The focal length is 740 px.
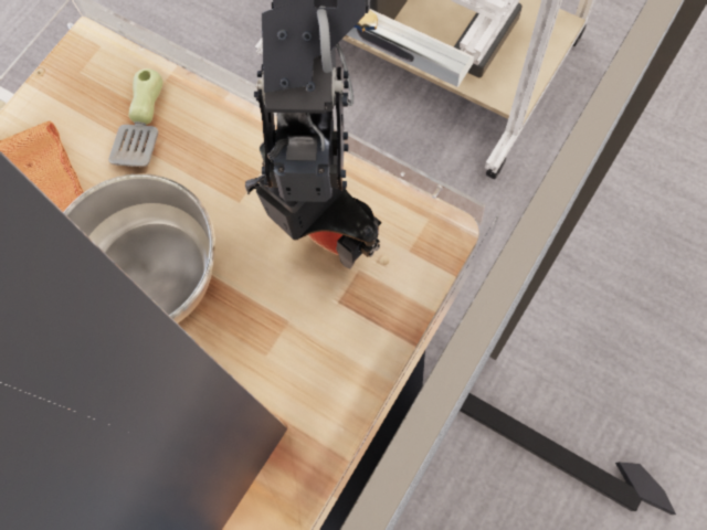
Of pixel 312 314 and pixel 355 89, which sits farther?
pixel 355 89

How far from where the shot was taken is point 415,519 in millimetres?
1061

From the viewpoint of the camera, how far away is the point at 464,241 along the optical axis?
0.56m

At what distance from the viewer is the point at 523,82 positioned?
3.441ft

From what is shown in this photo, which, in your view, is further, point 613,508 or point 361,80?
point 361,80

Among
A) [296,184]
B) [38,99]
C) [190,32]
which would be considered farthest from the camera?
[190,32]

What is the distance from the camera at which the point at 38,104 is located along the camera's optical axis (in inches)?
24.45

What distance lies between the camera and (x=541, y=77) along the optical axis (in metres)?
1.20

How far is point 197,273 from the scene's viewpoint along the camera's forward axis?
22.07 inches

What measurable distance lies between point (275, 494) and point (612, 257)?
2.745 feet

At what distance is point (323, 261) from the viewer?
56.1 centimetres

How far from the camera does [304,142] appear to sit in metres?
0.41

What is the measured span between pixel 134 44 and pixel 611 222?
83.6 centimetres

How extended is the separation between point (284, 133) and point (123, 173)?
0.23m

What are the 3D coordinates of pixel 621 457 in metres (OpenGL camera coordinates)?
(0.388, -0.279, -1.076)

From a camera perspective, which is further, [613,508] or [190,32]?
[190,32]

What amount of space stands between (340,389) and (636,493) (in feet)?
2.27

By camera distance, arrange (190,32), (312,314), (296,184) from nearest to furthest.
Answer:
(296,184), (312,314), (190,32)

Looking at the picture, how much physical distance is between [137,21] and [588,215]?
88.6 cm

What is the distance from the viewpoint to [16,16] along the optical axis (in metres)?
1.40

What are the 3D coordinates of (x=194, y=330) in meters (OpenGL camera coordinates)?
(-0.117, -0.048, -0.547)

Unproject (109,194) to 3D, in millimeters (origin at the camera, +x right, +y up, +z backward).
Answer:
(-179, 52, -546)

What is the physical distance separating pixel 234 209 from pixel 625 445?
765 millimetres
